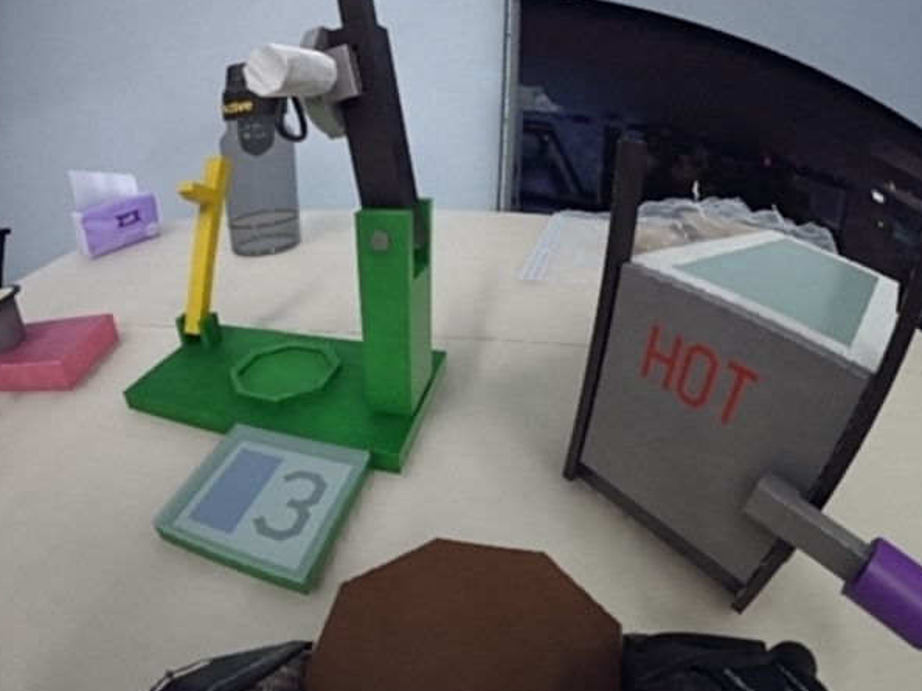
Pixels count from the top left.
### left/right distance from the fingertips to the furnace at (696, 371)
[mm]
65 millimetres to the right

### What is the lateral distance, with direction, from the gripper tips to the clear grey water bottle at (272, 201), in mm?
176 millimetres to the left

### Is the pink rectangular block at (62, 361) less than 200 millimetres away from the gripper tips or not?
nope

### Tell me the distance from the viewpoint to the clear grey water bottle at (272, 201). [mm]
408 millimetres

